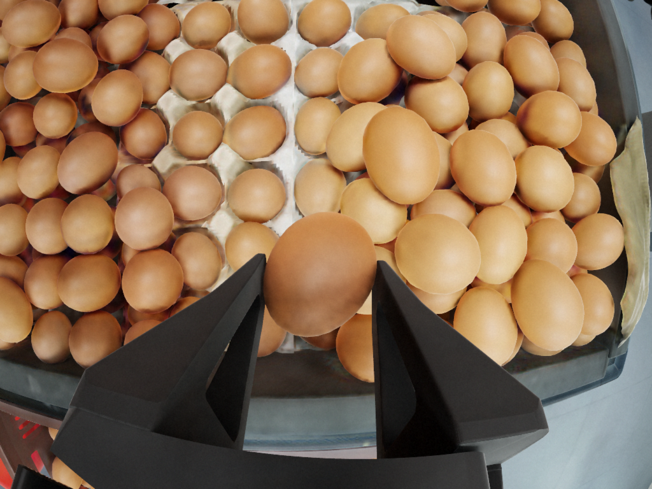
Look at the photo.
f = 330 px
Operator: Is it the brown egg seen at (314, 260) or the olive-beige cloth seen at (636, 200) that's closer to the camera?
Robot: brown egg
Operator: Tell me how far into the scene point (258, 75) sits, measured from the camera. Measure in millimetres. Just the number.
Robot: 211
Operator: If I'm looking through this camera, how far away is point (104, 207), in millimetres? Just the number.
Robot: 190
